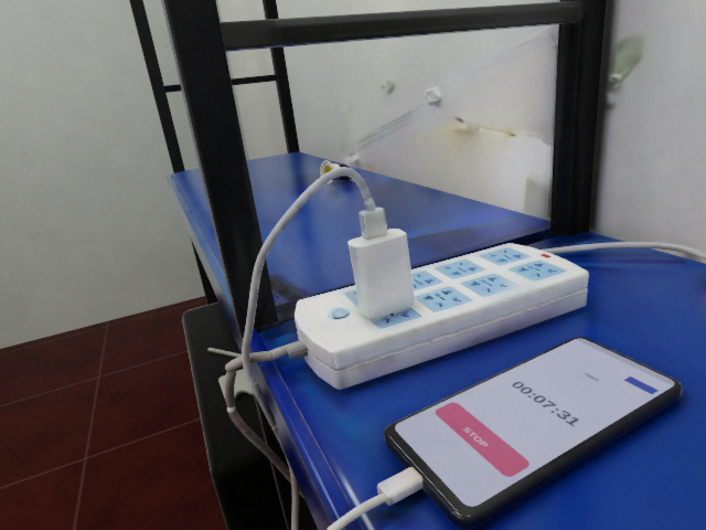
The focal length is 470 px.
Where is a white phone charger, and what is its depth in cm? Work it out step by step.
Pixel: (382, 274)
Endpoints: (370, 197), (389, 313)
Size in the image = sqrt((389 - 370)^2 + (313 - 197)^2) = 118 px
Physical size ≈ 8.3 cm
Distance from the camera = focal length * physical size / size in the image = 470 * 8.3 / 118 = 33.1 cm
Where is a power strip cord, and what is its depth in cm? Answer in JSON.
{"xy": [265, 447], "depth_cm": 43.0}
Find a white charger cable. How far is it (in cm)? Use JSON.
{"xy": [265, 252], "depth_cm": 29.6}
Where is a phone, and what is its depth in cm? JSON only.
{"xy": [473, 448], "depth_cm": 24.2}
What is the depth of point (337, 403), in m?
0.31
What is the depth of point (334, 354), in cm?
30.2
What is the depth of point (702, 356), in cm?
30.9
